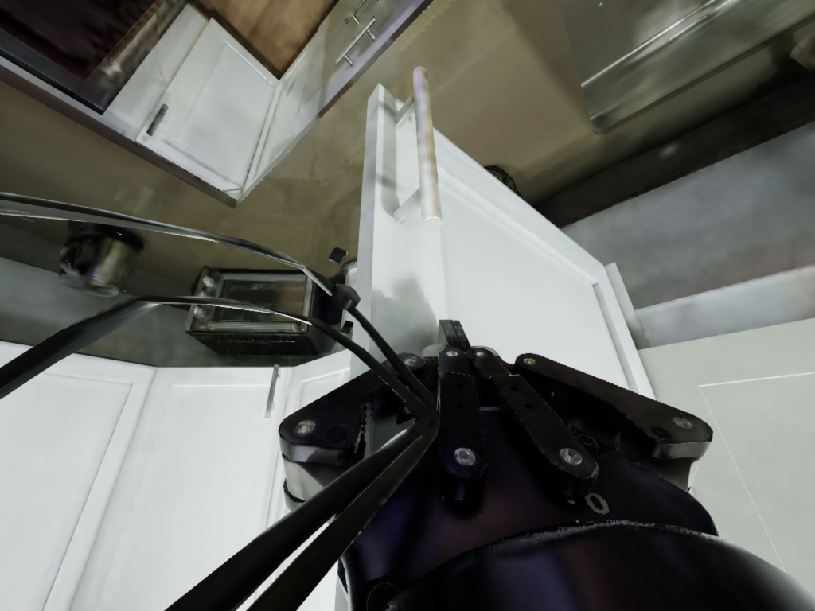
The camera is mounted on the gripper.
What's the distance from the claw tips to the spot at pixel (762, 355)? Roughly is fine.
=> 44 centimeters
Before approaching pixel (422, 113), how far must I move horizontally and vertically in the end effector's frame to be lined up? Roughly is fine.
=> 1 centimeter left and 13 centimeters up
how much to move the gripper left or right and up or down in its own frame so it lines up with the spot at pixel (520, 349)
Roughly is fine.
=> 7 centimeters right, then 5 centimeters down
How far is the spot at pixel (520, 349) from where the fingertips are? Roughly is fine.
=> 11 centimeters
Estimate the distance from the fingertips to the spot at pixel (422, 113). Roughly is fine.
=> 15 centimeters
